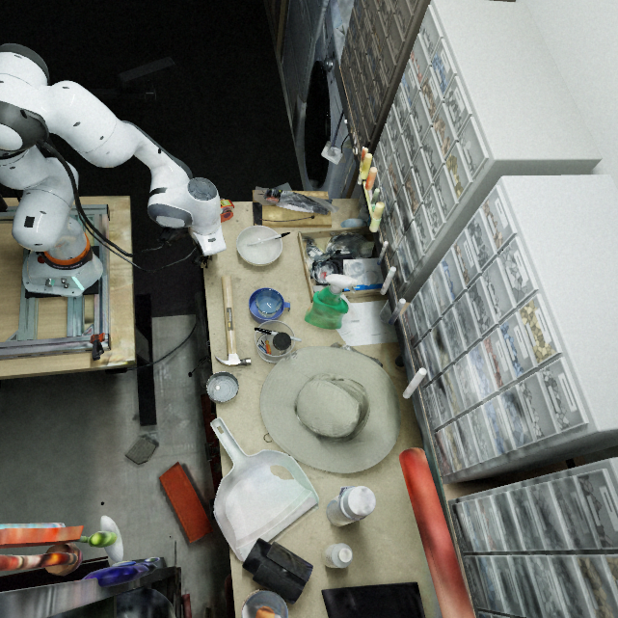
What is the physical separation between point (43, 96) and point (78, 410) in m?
1.565

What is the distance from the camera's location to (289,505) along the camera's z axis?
4.200 ft

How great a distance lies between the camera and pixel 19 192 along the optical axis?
8.670 feet

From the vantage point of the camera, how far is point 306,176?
114.27 inches

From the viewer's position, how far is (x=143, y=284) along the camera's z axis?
251.8 cm

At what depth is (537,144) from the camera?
65.6 centimetres

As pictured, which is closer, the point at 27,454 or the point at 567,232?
the point at 567,232

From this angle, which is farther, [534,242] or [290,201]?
[290,201]

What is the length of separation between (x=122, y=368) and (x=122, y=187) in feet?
5.044

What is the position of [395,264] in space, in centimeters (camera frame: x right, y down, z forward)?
(17.0, -8.6, 97.3)

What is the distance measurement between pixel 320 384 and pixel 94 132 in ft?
2.533

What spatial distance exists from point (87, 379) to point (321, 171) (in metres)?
1.412

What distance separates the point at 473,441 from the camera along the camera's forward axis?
71.9 centimetres

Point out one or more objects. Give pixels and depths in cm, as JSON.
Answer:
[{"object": "white dustpan", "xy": [239, 497], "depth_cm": 127.3}, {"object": "flat black rectangle", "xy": [351, 610], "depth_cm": 118.4}, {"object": "purple utensil", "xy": [121, 574], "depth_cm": 76.3}, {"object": "black cylinder", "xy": [264, 567], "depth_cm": 113.0}, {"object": "wide brim hat", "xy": [334, 419], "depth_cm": 126.6}]

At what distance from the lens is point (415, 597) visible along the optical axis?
3.988ft

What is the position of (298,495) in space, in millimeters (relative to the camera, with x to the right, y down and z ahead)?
(-27, 485, 1297)

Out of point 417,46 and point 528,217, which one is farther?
point 417,46

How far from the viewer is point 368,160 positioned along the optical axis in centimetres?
103.4
